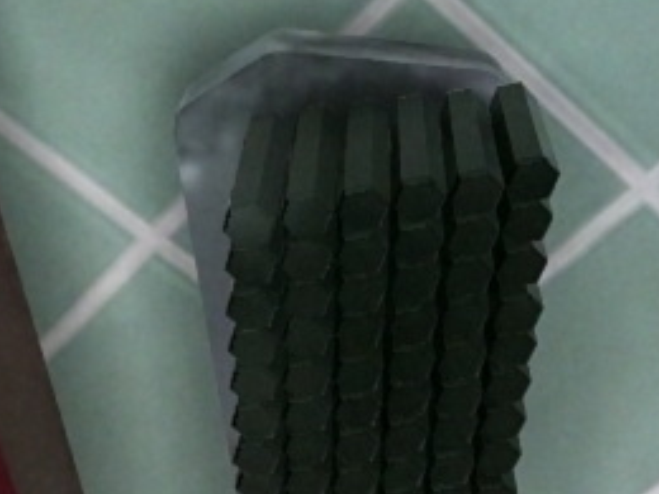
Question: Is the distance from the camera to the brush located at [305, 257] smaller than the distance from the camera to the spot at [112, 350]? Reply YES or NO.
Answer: YES

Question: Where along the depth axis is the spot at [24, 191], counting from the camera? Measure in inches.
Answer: 5.4 in

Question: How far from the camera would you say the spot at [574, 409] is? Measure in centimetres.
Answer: 15.2 cm

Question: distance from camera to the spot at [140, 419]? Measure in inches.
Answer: 6.1 in

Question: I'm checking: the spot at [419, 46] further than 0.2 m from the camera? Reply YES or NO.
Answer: NO

